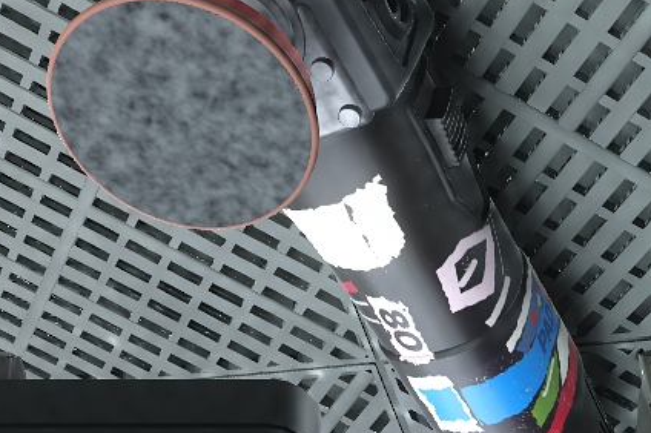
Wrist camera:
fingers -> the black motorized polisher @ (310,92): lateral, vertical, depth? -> Left: 7 mm, then up: 24 mm, then forward: 131 mm
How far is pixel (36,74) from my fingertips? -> 315 mm
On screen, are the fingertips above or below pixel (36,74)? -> Below
